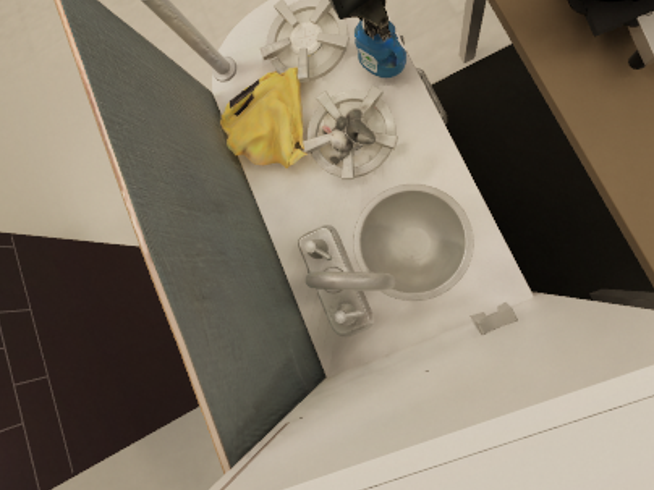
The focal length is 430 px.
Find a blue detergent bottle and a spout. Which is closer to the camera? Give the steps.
Blue detergent bottle: pixel (376, 60), depth ≈ 57.6 cm
Spout: pixel (361, 285), depth ≈ 44.1 cm
Depths: 44.1 < 57.6
Closer: spout
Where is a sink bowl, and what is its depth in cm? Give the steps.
Pixel: (433, 249)
Edge pixels: (372, 199), (456, 283)
Size in the image = √((456 - 372)² + (283 - 199)²) = 119 px
Physical size ≈ 16.0 cm
Depth = focal length × physical size / size in the image = 430 × 16.0 / 119 = 57.8 cm
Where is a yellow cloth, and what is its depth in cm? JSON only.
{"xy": [264, 107], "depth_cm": 60.6}
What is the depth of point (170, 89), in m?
0.535
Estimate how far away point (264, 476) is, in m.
0.264
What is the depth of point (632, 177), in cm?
43.9
